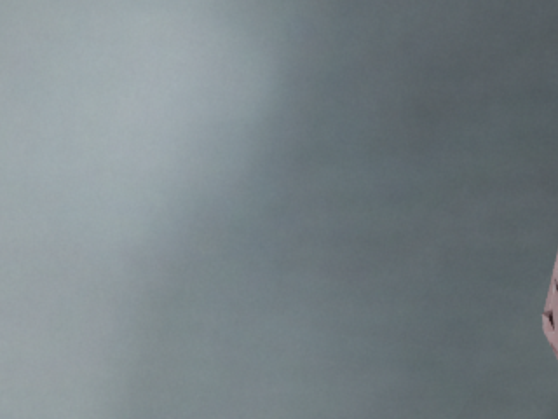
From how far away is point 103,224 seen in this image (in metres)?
1.099

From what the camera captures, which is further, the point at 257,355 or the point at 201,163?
the point at 257,355

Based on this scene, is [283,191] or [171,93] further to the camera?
[283,191]

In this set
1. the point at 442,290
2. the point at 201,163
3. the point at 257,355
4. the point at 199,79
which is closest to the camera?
the point at 199,79

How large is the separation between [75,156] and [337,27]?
12.85 inches

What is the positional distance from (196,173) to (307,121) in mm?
143

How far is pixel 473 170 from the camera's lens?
1047 millimetres

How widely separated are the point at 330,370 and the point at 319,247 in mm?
226

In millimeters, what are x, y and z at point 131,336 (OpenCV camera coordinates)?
(-195, 167, 1224)

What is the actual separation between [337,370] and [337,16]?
53.1 centimetres

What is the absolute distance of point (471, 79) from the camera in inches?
38.26

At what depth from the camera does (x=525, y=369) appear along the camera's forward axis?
1.260 m

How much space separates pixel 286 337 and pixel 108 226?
0.287 m

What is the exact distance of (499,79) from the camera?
972mm

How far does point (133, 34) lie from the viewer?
3.071 ft

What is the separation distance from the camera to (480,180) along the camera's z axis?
1056 millimetres

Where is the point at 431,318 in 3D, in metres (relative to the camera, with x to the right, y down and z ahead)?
(0.193, 0.138, 1.199)

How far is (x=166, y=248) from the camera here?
3.688 feet

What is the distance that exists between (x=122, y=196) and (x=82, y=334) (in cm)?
24.9

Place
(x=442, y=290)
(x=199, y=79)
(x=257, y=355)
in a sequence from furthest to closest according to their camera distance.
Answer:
(x=257, y=355) → (x=442, y=290) → (x=199, y=79)

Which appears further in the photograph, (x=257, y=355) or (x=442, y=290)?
(x=257, y=355)

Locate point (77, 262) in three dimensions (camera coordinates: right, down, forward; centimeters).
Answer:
(-24.9, 6.6, 114.0)

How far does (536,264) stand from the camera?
1.138 m
